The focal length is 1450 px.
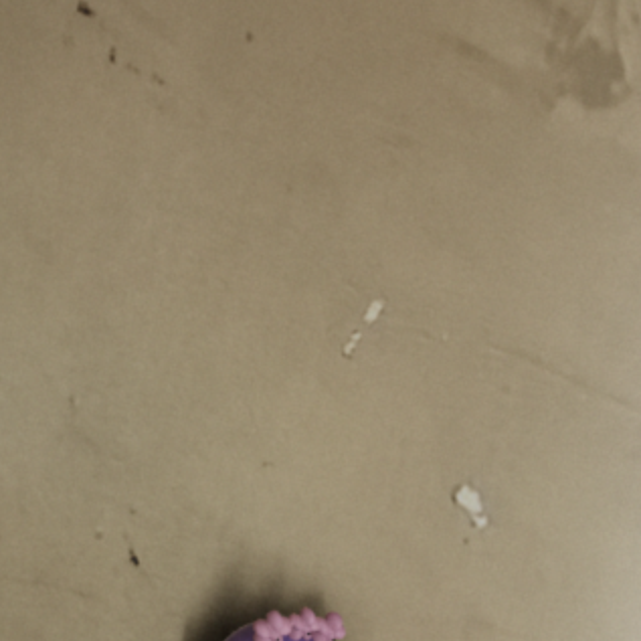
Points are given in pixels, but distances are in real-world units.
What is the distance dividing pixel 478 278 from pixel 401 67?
2.08 inches

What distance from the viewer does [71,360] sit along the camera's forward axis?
349 millimetres

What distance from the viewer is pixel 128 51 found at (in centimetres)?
34.2

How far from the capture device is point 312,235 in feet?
1.134

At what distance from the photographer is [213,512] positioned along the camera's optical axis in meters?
0.353

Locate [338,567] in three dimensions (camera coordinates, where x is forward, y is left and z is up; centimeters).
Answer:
(35.4, -0.4, -5.9)

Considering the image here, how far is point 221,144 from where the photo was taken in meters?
0.344

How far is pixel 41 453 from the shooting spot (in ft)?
1.154

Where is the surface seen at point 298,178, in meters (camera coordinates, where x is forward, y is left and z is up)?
(0.344, 0.005, 0.034)

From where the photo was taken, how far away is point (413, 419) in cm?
35.0

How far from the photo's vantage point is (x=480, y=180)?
0.344 meters

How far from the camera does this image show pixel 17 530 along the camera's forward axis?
35.4 cm

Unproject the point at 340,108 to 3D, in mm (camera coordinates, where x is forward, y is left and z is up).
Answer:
(343, -5, 50)
